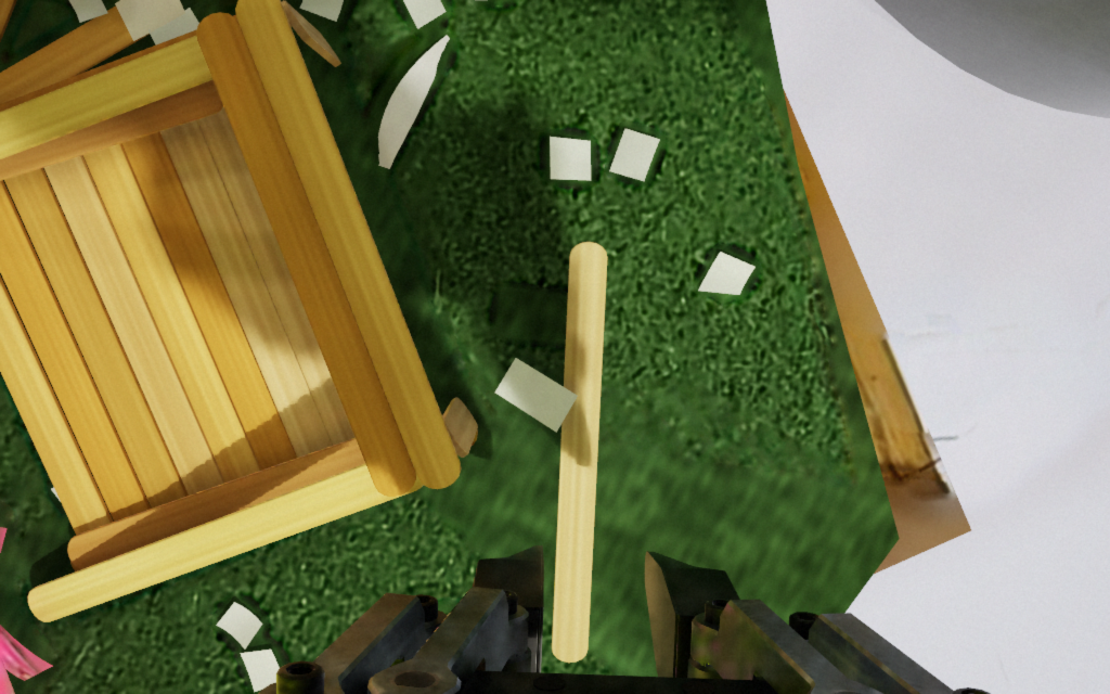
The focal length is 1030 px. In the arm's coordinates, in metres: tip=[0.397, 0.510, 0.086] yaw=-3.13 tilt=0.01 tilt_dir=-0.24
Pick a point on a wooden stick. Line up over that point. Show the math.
Wooden stick: pixel (572, 530)
Spot straight below the gripper: (588, 521)
Offset right in the image ~ -0.004 m
Offset up in the image ~ -0.003 m
Image right, in the arm's axes = (cos(yaw), sin(yaw)) = (cos(-3.13), sin(-3.13)) = (-1.000, -0.012)
Image up, in the arm's axes = (-sin(yaw), cos(yaw)) = (0.012, -1.000)
Move = offset right * image right + offset up * image up = -0.004 * (-1.000, -0.012) + (-0.003) * (0.012, -1.000) = (0.004, 0.003) m
Goal = tip + move = (0.397, 0.510) + (0.004, 0.003) = (0.401, 0.513) m
Length of the move = sqrt(0.004**2 + 0.003**2) = 0.005 m
Already lined up (within 0.02 m)? 0.005 < 0.02, so yes
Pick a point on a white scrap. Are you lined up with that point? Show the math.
White scrap: pixel (565, 165)
Spot straight below the gripper: (588, 521)
Offset right in the image ~ -0.010 m
Offset up in the image ~ 0.090 m
Image right, in the arm's axes = (cos(yaw), sin(yaw)) = (cos(-3.13), sin(-3.13)) = (-1.000, -0.012)
Image up, in the arm's axes = (-sin(yaw), cos(yaw)) = (0.012, -1.000)
Move = offset right * image right + offset up * image up = -0.010 * (-1.000, -0.012) + 0.090 * (0.012, -1.000) = (0.011, -0.090) m
Goal = tip + move = (0.397, 0.510) + (0.011, -0.090) = (0.408, 0.420) m
Length of the move = sqrt(0.011**2 + (-0.090)**2) = 0.091 m
Lined up (within 0.02 m)? 0.091 >= 0.02, so no
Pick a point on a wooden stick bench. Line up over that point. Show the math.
Wooden stick bench: pixel (313, 422)
Spot straight below the gripper: (588, 521)
Offset right in the image ~ -0.072 m
Offset up in the image ~ 0.024 m
Image right, in the arm's axes = (cos(yaw), sin(yaw)) = (cos(-3.13), sin(-3.13)) = (-1.000, -0.012)
Image up, in the arm's axes = (-sin(yaw), cos(yaw)) = (0.012, -1.000)
Move = offset right * image right + offset up * image up = -0.072 * (-1.000, -0.012) + 0.024 * (0.012, -1.000) = (0.072, -0.023) m
Goal = tip + move = (0.397, 0.510) + (0.072, -0.023) = (0.469, 0.487) m
Length of the move = sqrt(0.072**2 + (-0.023)**2) = 0.076 m
Already lined up (within 0.02 m)? 0.076 >= 0.02, so no
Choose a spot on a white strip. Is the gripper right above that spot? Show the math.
White strip: pixel (391, 126)
Spot straight below the gripper: (588, 521)
Offset right in the image ~ -0.054 m
Offset up in the image ~ 0.099 m
Image right, in the arm's axes = (cos(yaw), sin(yaw)) = (cos(-3.13), sin(-3.13)) = (-1.000, -0.012)
Image up, in the arm's axes = (-sin(yaw), cos(yaw)) = (0.012, -1.000)
Move = offset right * image right + offset up * image up = -0.054 * (-1.000, -0.012) + 0.099 * (0.012, -1.000) = (0.055, -0.098) m
Goal = tip + move = (0.397, 0.510) + (0.055, -0.098) = (0.452, 0.412) m
Length of the move = sqrt(0.055**2 + (-0.098)**2) = 0.112 m
Lined up (within 0.02 m)? 0.112 >= 0.02, so no
